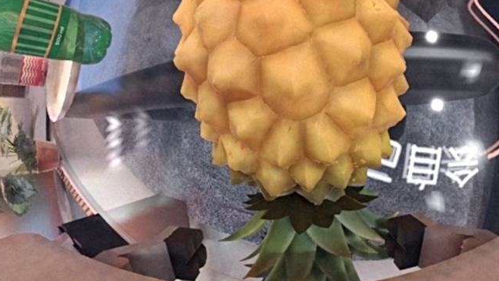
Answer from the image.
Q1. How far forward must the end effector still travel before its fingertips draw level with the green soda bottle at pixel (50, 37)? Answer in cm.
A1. Around 3.5 cm to go.

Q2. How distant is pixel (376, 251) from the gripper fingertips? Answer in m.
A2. Around 0.048 m to pixel (376, 251).

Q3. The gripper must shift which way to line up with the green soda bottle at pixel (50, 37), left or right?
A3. Left, that's it.

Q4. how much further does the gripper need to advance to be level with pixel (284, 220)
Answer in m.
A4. Roughly 0.006 m.

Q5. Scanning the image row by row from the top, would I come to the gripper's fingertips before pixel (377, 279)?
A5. Yes.

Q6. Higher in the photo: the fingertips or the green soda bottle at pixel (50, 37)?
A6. In the photo, the green soda bottle at pixel (50, 37) appears higher than the fingertips.

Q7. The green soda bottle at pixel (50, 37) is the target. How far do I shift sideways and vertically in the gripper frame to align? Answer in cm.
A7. You'd move 24.2 cm left and 14.2 cm up.

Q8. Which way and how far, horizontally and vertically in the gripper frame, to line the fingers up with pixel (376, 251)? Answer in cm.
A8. Go 4.3 cm right and 1.7 cm down.

